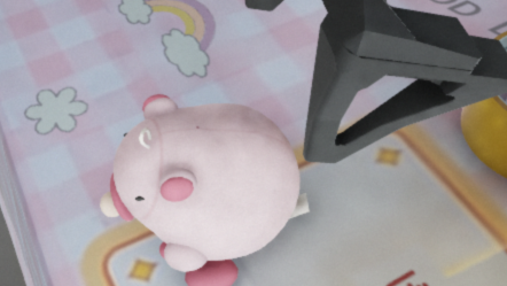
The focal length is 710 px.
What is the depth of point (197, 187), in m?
0.308
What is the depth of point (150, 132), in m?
0.316
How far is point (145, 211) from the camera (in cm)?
31.6
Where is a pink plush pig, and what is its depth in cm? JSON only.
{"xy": [205, 157], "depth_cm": 30.9}
